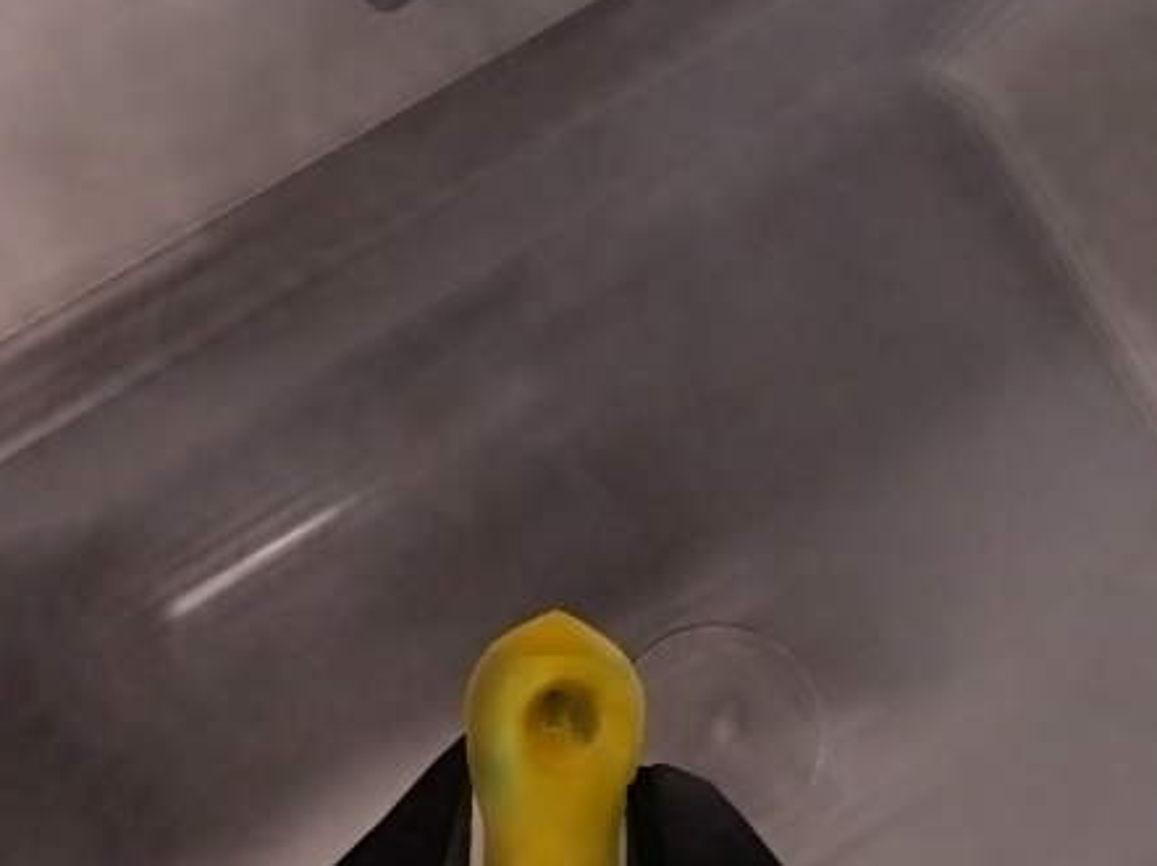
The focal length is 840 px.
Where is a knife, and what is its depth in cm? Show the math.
Location: (541, 686)
Edges: (467, 750), (640, 750)
Size in pixels = 640 - 467 = 173 px
True size ≈ 2.0 cm
Distance = focal length · true size / size in pixels = 840 · 2.0 / 173 = 9.7 cm
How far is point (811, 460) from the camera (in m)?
0.147
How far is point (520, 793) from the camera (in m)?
0.092
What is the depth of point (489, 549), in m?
0.146
